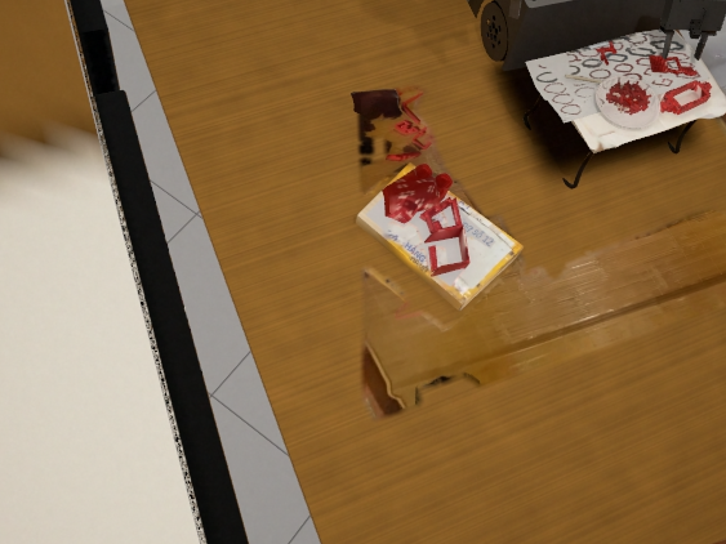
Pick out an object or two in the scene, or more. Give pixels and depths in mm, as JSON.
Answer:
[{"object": "white rectangular box", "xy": [484, 248], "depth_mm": 2387}, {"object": "instruction sheets", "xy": [629, 63], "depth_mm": 2491}, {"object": "red rectangular frame assembly", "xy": [666, 103], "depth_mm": 2411}]

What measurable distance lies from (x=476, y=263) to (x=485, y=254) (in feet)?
0.131

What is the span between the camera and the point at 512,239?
7.912 feet

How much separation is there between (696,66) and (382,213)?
1.003m

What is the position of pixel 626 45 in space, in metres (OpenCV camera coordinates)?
(0.756, -0.651, 2.521)

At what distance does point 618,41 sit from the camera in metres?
2.525

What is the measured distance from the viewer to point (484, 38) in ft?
9.018

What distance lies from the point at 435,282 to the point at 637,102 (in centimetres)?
75.0

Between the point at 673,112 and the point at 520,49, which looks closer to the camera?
the point at 673,112

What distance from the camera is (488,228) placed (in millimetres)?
2417

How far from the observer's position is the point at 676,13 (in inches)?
93.44

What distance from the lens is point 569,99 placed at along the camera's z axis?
7.883 ft

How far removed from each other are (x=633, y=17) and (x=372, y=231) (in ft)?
3.500

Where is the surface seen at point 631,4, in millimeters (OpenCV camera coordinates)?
(792, -791, 2591)

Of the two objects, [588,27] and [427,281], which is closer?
[427,281]

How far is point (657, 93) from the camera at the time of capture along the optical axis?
2.452 m

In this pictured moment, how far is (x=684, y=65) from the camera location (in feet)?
8.246
